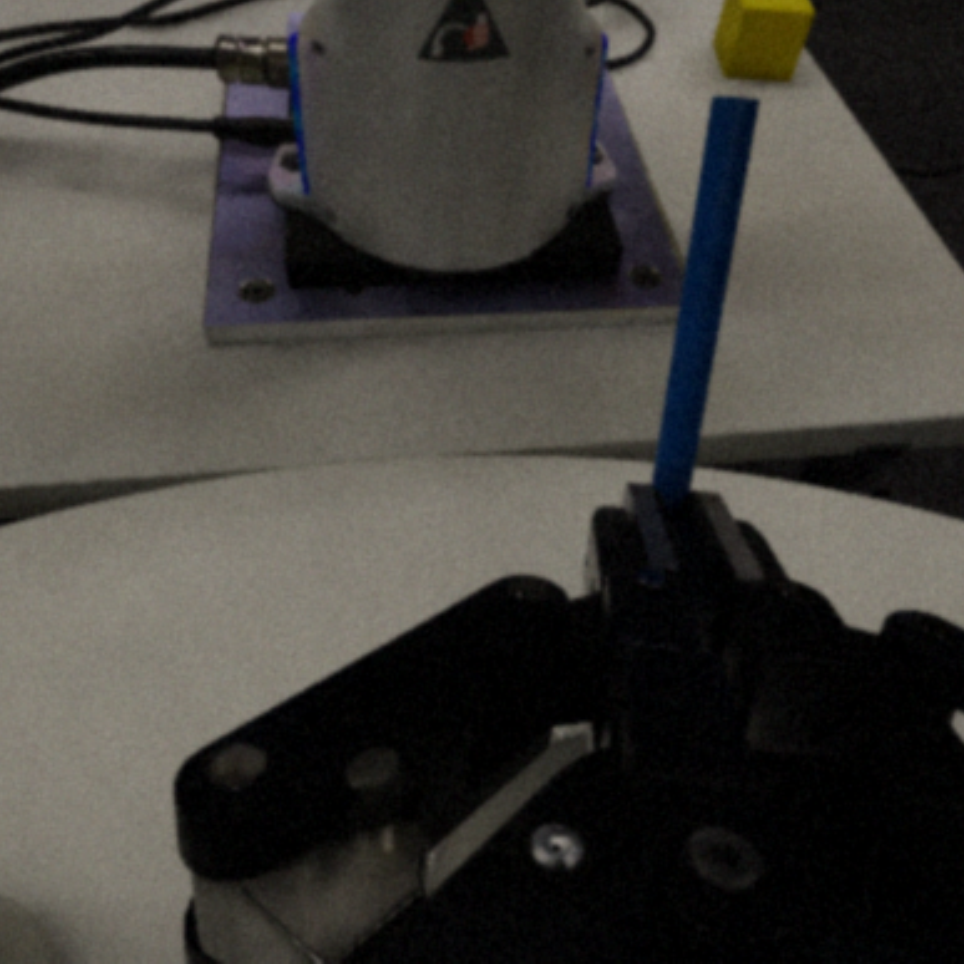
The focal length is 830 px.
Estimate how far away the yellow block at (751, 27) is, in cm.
59.9
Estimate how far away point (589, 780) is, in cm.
8.6
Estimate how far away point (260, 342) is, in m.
0.410
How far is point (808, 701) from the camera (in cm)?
9.9
